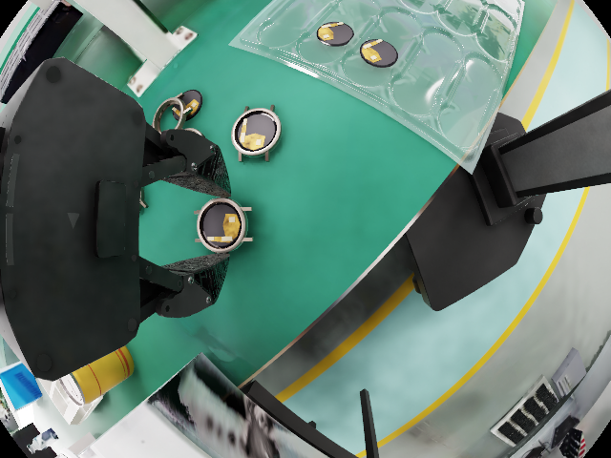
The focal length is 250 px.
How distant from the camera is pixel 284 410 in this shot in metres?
0.217

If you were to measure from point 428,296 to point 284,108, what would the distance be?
0.633 m

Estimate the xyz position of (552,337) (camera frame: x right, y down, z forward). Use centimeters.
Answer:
(137.8, 60.5, 79.3)

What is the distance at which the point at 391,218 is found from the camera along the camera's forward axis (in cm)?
18.8

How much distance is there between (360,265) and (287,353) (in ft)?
3.051

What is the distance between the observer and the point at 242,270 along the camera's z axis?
20.3 cm

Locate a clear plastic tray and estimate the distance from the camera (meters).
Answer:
[459,67], 0.170 meters

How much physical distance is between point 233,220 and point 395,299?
88.1 cm

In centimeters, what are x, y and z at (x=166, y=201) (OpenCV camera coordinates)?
(-13.4, -2.6, 21.2)

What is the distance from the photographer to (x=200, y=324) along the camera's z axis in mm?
209

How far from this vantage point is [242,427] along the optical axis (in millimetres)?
148

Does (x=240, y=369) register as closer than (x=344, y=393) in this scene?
Yes

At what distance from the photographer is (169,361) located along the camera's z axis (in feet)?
0.707

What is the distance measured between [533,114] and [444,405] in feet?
5.121

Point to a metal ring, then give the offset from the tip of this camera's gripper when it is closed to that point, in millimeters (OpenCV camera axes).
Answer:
(162,108), offset (-82, -122, 9)

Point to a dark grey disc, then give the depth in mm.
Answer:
(339,33), 186 mm

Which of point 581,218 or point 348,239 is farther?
point 581,218

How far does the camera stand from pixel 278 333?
200mm

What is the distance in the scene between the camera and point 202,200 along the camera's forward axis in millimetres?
207

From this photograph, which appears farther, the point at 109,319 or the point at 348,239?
the point at 348,239
